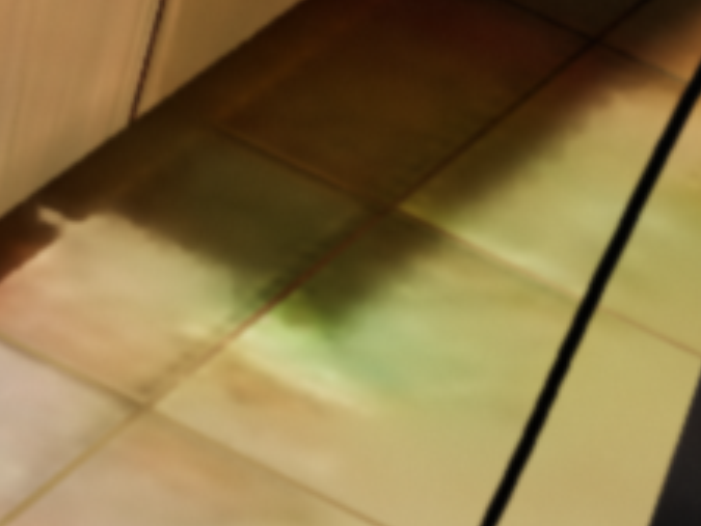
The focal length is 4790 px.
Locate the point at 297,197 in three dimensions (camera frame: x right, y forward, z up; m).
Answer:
(-0.035, 3.132, 0.043)

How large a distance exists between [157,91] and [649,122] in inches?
19.38

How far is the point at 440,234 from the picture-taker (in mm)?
3140

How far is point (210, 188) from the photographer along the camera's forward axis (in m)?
3.111

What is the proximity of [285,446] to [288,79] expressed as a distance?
47.2 cm

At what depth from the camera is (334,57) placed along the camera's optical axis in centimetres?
331.9

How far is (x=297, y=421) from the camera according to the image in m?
2.891

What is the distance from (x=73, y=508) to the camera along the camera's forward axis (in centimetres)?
274.3

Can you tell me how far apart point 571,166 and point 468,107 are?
0.288ft

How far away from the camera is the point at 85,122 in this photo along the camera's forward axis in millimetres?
2898

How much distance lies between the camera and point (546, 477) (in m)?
2.914

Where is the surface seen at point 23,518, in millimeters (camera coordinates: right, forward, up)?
(-186, 2721, -145)

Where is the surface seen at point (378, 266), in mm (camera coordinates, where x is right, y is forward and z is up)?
(18, 3083, -2)

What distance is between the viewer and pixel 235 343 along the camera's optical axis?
2.950m

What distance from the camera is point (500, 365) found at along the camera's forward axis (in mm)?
3015

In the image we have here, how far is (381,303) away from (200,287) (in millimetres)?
122
